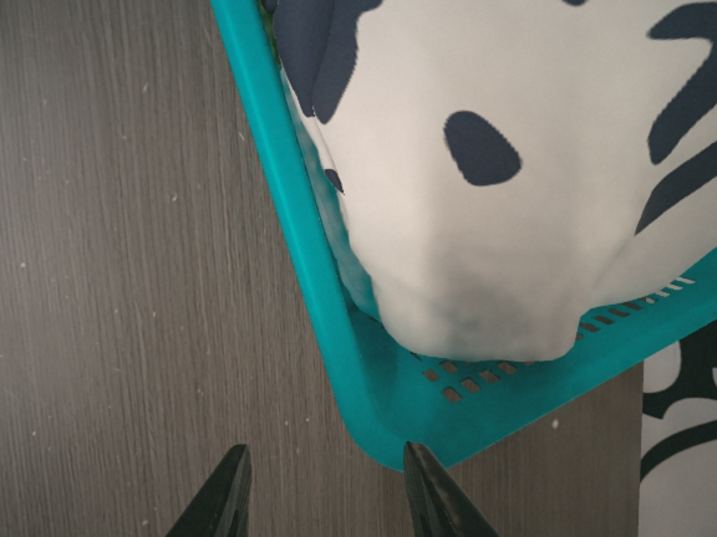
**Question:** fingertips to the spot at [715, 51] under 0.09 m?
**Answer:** No

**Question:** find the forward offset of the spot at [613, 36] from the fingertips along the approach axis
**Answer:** Around 0.077 m forward.

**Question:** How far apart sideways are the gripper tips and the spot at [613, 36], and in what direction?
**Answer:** Something like 0.101 m right.

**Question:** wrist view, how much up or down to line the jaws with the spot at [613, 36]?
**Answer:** Jog 0.115 m up.

